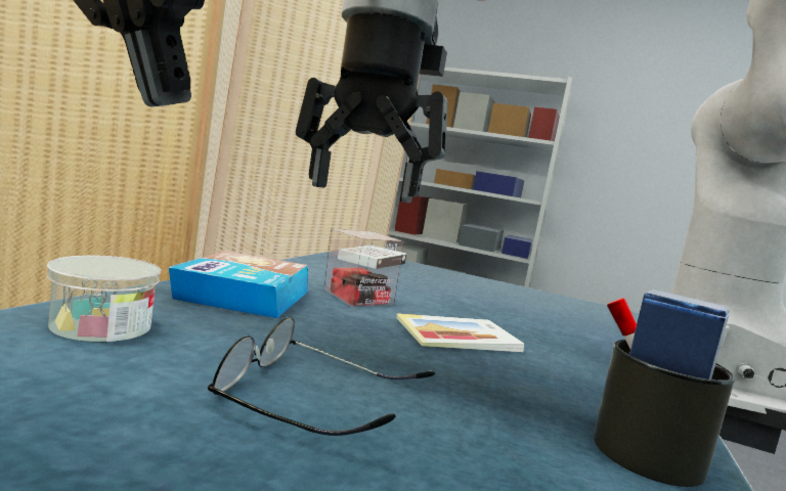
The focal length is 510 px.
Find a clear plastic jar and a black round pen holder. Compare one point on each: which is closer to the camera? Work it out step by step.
Clear plastic jar: pixel (99, 312), depth ≈ 46.8 cm
Black round pen holder: pixel (666, 448), depth ≈ 38.7 cm
Compare the depths: 38.7 < 46.8
Answer: black round pen holder
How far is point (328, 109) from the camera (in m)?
1.55
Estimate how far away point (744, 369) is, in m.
0.57
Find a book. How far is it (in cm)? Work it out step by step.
Pixel: (492, 337)
Edges: (407, 329), (514, 337)
Size in pixels = √((514 − 407)² + (337 − 329)²) = 107 px
Physical size ≈ 14.8 cm
Distance from the camera = focal length × physical size / size in pixels = 510 × 14.8 / 107 = 70.5 cm
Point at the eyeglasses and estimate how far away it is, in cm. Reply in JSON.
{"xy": [276, 349], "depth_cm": 49.3}
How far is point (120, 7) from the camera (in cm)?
25.9
